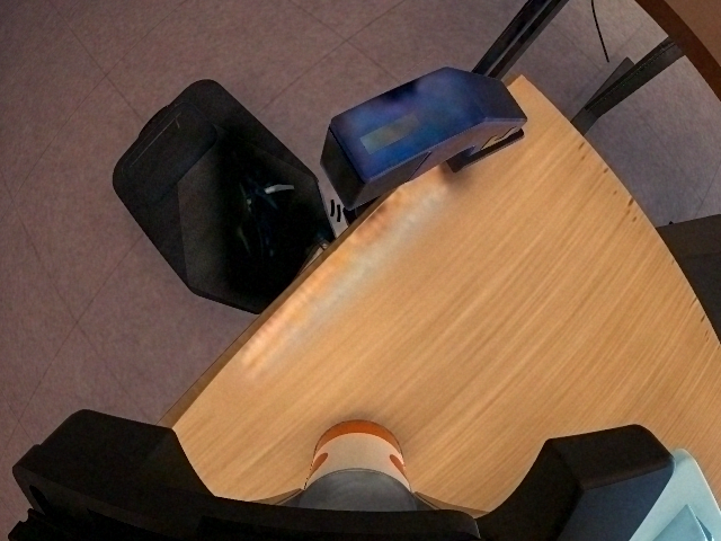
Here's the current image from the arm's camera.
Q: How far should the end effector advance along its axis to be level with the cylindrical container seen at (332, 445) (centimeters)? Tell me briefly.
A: The axial distance from the jaws to the cylindrical container seen at (332, 445) is 2.0cm.
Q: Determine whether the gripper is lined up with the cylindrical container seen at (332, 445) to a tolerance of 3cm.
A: Yes.
